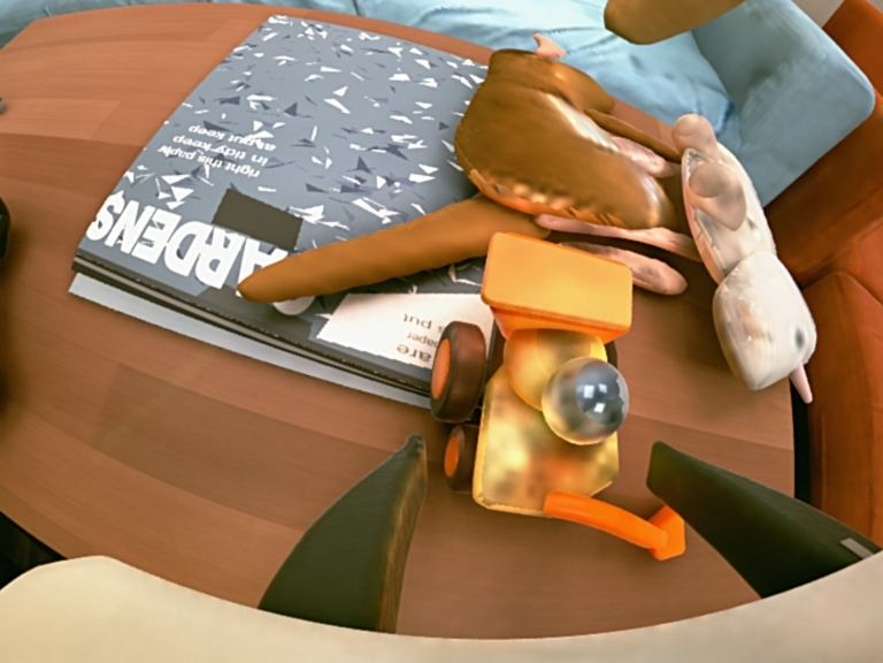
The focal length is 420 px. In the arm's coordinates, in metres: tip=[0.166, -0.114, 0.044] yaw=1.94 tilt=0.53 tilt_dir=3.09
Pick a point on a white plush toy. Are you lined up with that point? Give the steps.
White plush toy: pixel (752, 343)
Going straight down, the gripper lands at: (516, 473)
Gap right in the image ≈ 0.108 m
Gap up in the image ≈ 0.056 m
Image right, in the arm's axes = (cos(yaw), sin(yaw)) = (cos(1.94), sin(1.94)) = (-0.361, 0.933)
Image up, in the arm's axes = (-sin(yaw), cos(yaw)) = (-0.933, -0.361)
Move = gap right · image right + gap up · image up = 0.108 · (-0.361, 0.933) + 0.056 · (-0.933, -0.361) = (-0.091, 0.081) m
Target = tip + move = (0.166, -0.114) + (-0.091, 0.081) = (0.075, -0.033) m
Length of the move = √((-0.091)² + 0.081²) = 0.122 m
Lined up (within 0.02 m)? 0.122 ≥ 0.02, so no
